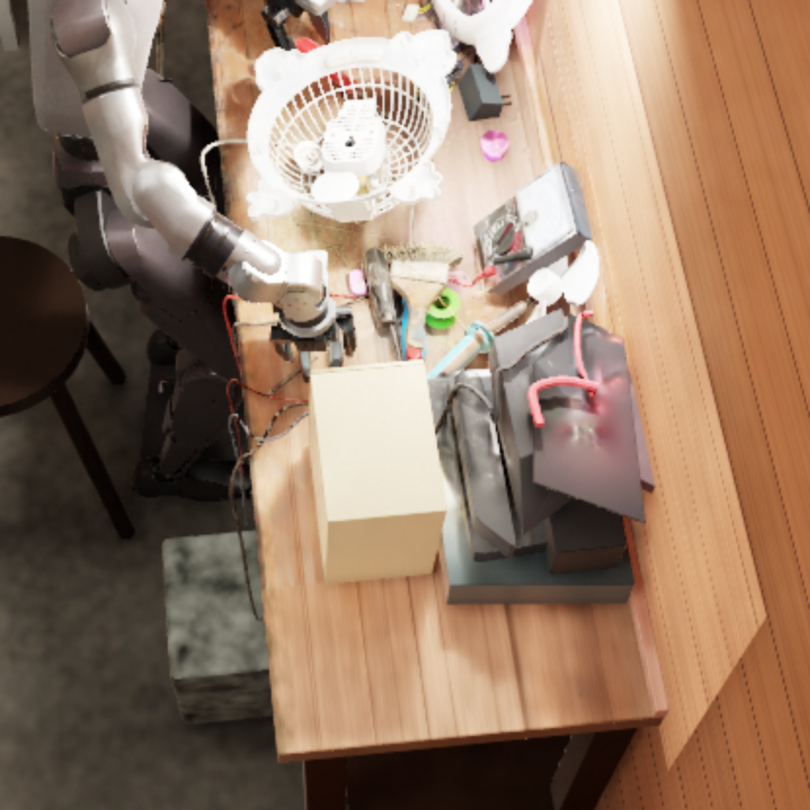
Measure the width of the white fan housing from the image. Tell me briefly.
roughly 0.8 feet
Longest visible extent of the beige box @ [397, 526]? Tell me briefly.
0.8 feet end to end.
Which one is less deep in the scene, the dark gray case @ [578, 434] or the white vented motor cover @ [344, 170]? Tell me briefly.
The dark gray case is closer.
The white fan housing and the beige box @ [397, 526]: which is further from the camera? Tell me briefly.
Looks like the white fan housing.
